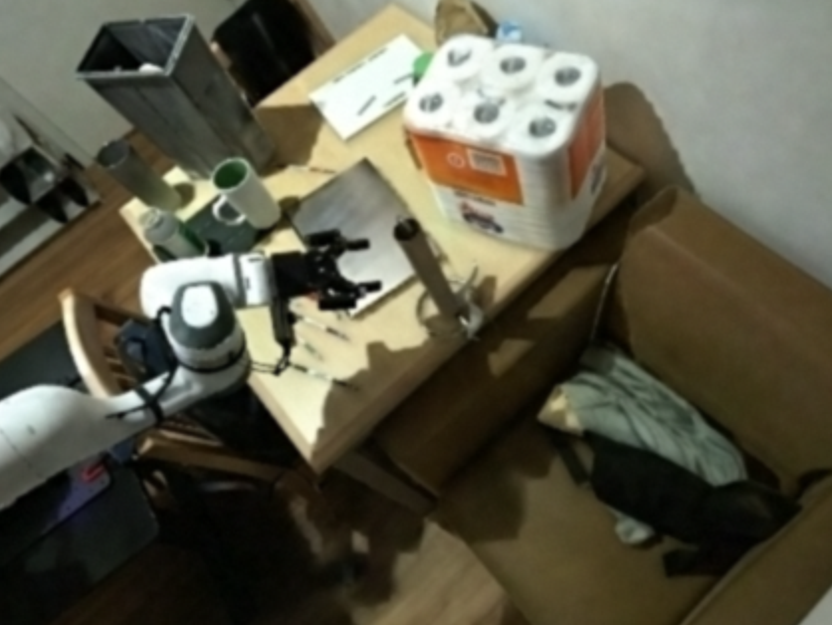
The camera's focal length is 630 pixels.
width of the paper towel pack near 482,148 in scene ... 0.4 meters
larger camera distance the steel tumbler or the paper towel pack near 482,148 ... the steel tumbler
the dark cloth near 759,512 observed depth ... 1.2 meters
true distance the steel tumbler near 114,164 to the paper towel pack near 482,148 ... 0.9 meters
the grey bin near 202,140 camera range ... 1.4 meters
